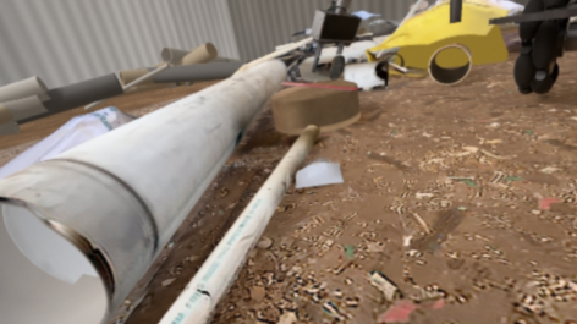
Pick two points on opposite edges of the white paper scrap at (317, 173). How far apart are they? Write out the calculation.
Physical span ~ 5.9 cm
Edge pixels: (295, 176), (341, 171)
Span in pixels = sqrt((341 - 295)**2 + (176 - 171)**2) = 46 px
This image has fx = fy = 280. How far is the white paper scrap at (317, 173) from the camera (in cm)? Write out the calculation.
Distance = focal length * physical span / span in pixels = 280 * 5.9 / 46 = 35.9 cm
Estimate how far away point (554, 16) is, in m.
0.311
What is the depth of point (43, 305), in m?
0.210
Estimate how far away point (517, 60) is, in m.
0.426
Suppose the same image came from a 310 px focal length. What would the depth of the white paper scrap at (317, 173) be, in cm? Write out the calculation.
Distance = focal length * physical span / span in pixels = 310 * 5.9 / 46 = 39.8 cm
